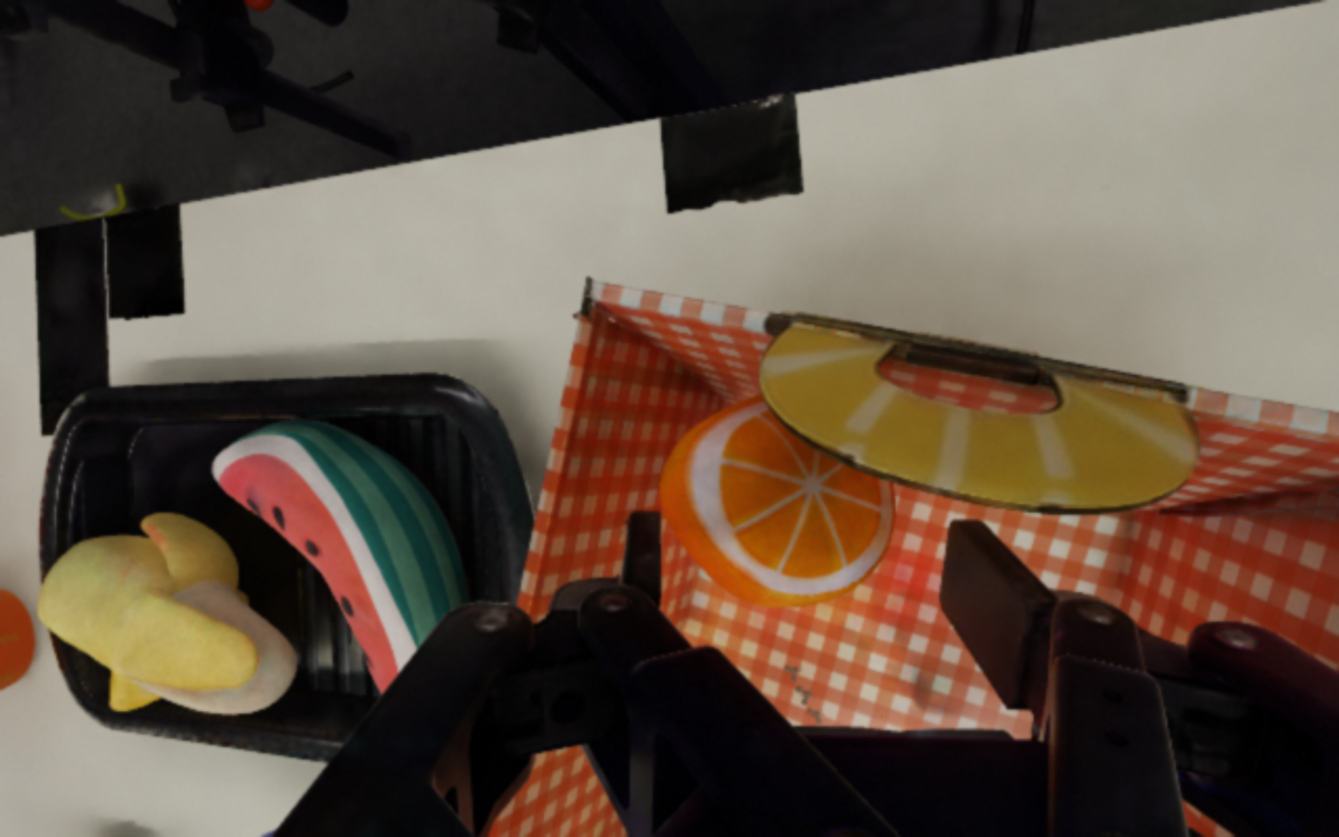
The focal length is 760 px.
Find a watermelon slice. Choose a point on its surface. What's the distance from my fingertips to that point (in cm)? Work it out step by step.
Where the fingertips would meet: at (799, 544), depth: about 17.2 cm
Watermelon slice: at (367, 507), depth: about 27.2 cm
Ahead = object depth - fingertip depth = 27.2 - 17.2 = 10.0 cm
Right of the fingertips: about -13.7 cm
Down from the fingertips: about 0.3 cm
Distance = sqrt(ahead^2 + right^2 + down^2) = sqrt(10.0^2 + (-13.7)^2 + 0.3^2) = 17.0 cm
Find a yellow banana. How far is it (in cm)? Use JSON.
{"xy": [157, 637], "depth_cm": 28.2}
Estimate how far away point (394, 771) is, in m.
0.084
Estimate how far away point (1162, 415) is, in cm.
14.2
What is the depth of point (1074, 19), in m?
0.929
